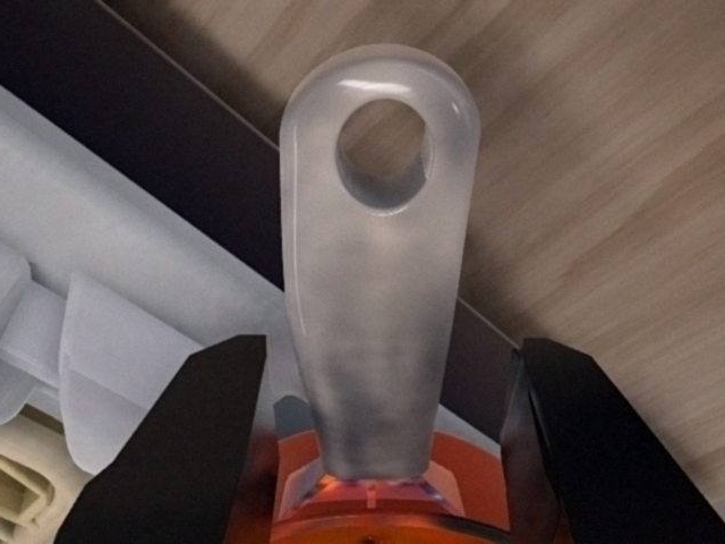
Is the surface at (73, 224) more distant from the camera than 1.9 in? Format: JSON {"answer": true}
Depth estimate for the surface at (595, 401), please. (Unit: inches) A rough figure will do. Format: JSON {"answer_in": 3}
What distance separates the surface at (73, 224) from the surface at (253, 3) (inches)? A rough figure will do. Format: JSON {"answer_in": 3}
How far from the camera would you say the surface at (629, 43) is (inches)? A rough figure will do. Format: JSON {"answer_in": 7}
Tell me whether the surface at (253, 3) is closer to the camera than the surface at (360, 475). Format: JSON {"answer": false}
